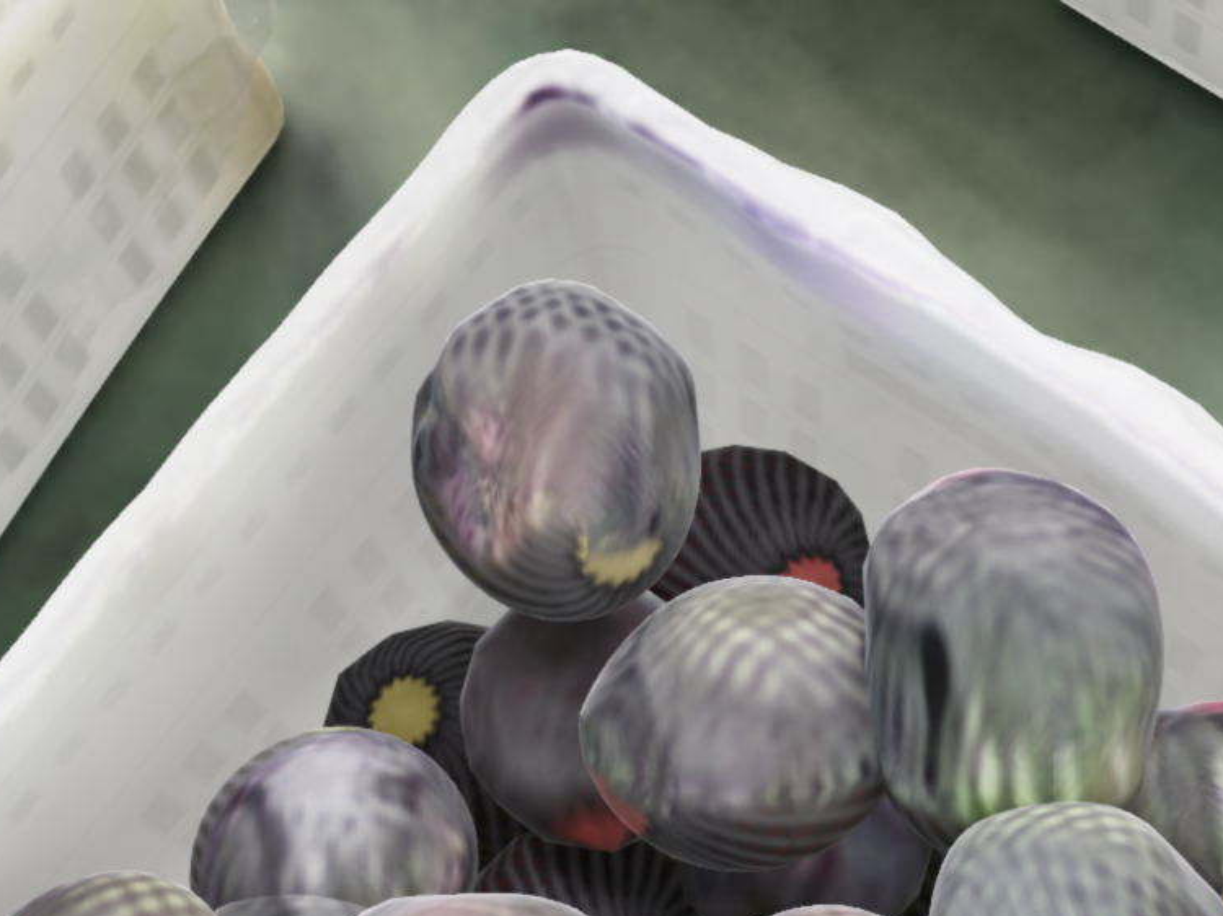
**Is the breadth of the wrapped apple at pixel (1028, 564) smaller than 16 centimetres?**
yes

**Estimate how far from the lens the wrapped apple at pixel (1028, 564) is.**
about 83.7 centimetres

